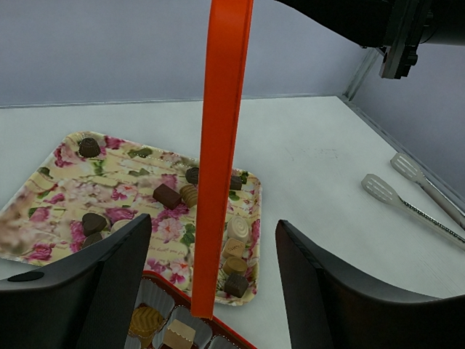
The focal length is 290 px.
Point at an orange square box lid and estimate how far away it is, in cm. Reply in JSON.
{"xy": [237, 19], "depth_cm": 9.1}
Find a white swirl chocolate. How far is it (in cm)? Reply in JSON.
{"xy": [240, 233], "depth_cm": 38.1}
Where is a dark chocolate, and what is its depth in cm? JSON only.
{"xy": [87, 147], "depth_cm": 41.7}
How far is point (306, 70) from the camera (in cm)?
75.9
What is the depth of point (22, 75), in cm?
47.9
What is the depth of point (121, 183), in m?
0.41
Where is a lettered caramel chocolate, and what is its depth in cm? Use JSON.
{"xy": [237, 250], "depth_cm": 36.5}
